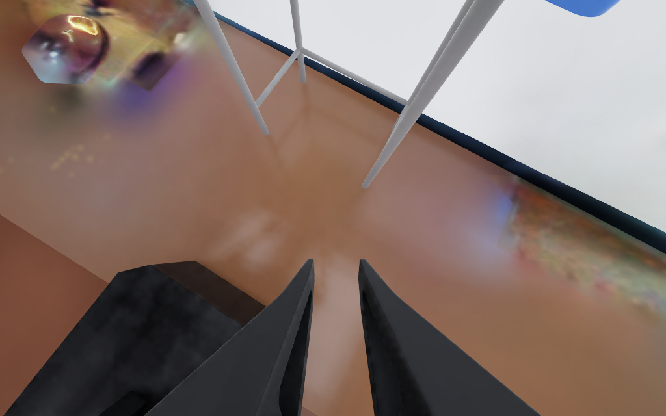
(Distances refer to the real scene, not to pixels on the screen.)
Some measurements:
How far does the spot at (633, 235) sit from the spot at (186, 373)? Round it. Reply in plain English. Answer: About 182 cm.
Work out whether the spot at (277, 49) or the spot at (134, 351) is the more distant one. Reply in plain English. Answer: The spot at (277, 49) is farther.
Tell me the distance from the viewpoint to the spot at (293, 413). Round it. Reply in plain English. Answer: It's 7 cm away.
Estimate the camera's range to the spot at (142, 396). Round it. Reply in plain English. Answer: It's about 52 cm away.
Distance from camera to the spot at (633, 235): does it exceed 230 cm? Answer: no
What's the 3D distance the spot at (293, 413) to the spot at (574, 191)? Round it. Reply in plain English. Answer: Looks like 133 cm.
